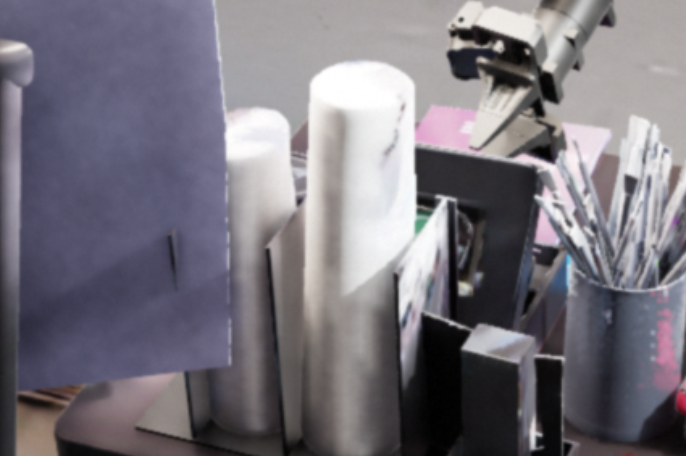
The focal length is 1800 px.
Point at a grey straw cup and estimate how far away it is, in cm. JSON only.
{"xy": [612, 356], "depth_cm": 148.9}
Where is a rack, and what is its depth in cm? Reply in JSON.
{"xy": [178, 406], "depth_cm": 158.7}
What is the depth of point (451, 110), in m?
2.017
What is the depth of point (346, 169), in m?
1.377
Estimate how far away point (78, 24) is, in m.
1.407
